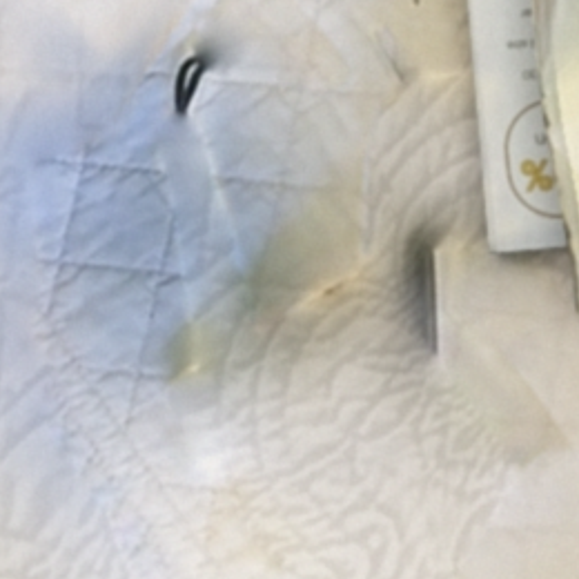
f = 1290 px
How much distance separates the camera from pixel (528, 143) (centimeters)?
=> 37.7 centimetres
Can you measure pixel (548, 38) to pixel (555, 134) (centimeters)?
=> 2.8 centimetres
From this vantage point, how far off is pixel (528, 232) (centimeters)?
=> 37.4 centimetres
